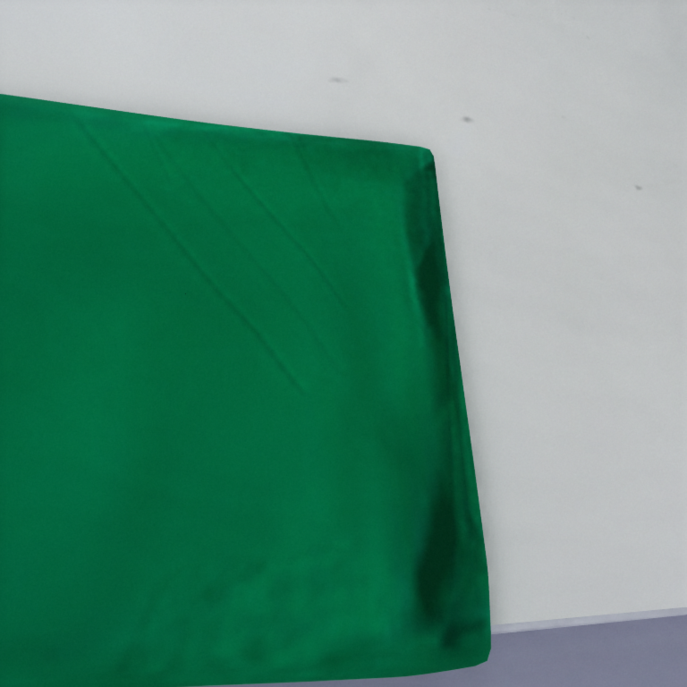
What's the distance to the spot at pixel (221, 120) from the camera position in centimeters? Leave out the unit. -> 11.9
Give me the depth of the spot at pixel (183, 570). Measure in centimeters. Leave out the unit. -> 8.4
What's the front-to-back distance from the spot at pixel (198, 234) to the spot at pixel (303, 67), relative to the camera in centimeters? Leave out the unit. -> 2.7
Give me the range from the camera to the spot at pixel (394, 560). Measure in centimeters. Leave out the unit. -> 9.2
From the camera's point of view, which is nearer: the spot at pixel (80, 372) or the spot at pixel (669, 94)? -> spot at pixel (80, 372)
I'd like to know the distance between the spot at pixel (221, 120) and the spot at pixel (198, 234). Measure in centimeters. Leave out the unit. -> 5.6
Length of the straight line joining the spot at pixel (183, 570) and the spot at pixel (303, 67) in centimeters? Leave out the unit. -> 19.5
